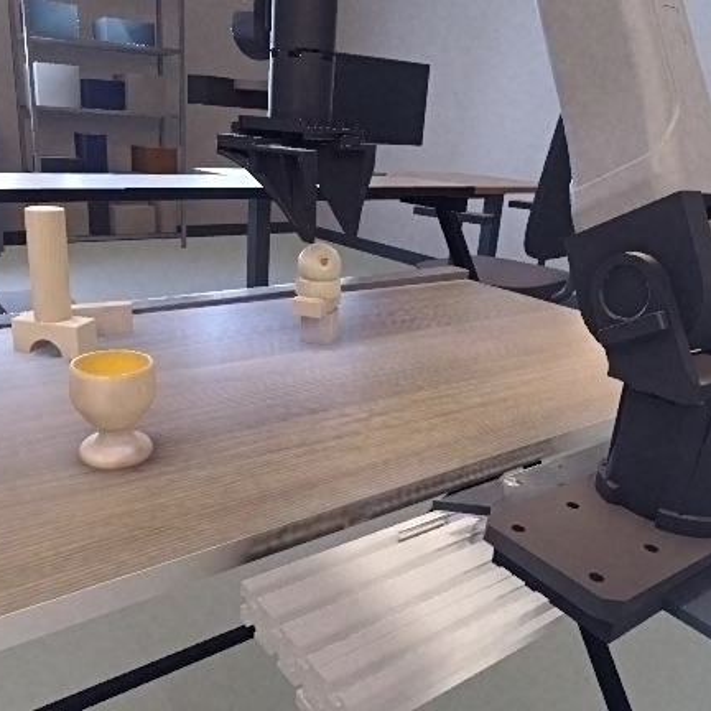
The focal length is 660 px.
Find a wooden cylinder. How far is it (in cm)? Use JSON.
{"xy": [45, 272], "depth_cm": 53.4}
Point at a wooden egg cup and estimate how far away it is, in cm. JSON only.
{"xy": [119, 392], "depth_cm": 36.7}
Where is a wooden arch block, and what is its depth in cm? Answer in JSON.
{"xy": [83, 341], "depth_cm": 55.4}
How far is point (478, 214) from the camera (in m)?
1.98
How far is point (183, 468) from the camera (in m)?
0.39
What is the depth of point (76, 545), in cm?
31.6
